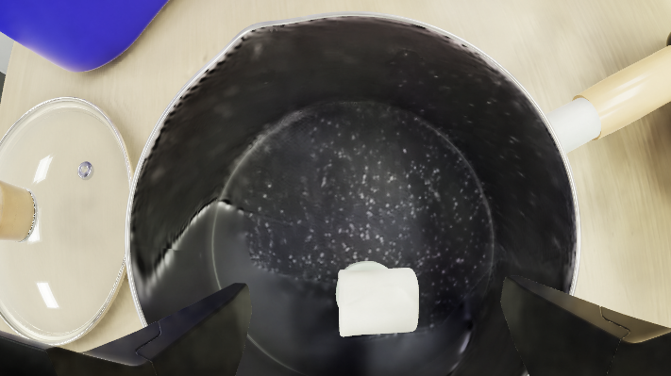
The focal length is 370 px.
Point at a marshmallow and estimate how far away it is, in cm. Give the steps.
Location: (372, 293)
Opposite edges: (338, 303), (418, 300)
Apparent size = sqrt((418 - 338)^2 + (303 - 300)^2) = 80 px
Actual size ≈ 3.0 cm
Distance from the camera = focal length * actual size / apparent size = 370 * 3.0 / 80 = 13.9 cm
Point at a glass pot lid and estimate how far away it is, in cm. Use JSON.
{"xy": [65, 250], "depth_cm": 16.9}
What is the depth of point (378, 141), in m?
0.200
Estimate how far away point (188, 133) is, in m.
0.142
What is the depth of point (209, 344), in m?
0.077
